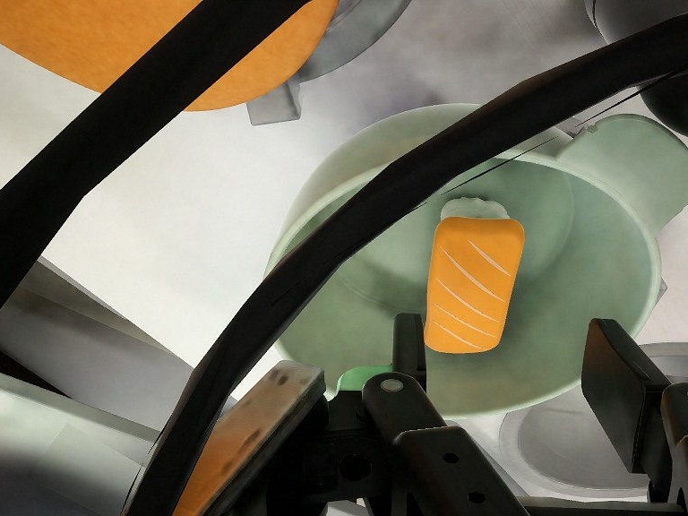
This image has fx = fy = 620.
Operator: Which one is closer up, the orange toy seen at <461, 248> or the spot at pixel <67, 182>?
Robot: spot at pixel <67, 182>
Operator: The spot at pixel <184, 90> is how far from the camera (centimeters)? Roughly is fine. Just the number.
Robot: 4
Operator: Pick the nearer of the spot at pixel <120, 37> and the spot at pixel <48, 275>.
Robot: spot at pixel <120, 37>
Operator: The spot at pixel <48, 275> to the orange toy seen at <461, 248>, how far (centimeters)? Roughly is fine. Just the number.
Robot: 153
Operator: Which is closer to where the photo was taken from, the spot at pixel <413, 273> or the spot at pixel <65, 30>?
Robot: spot at pixel <65, 30>
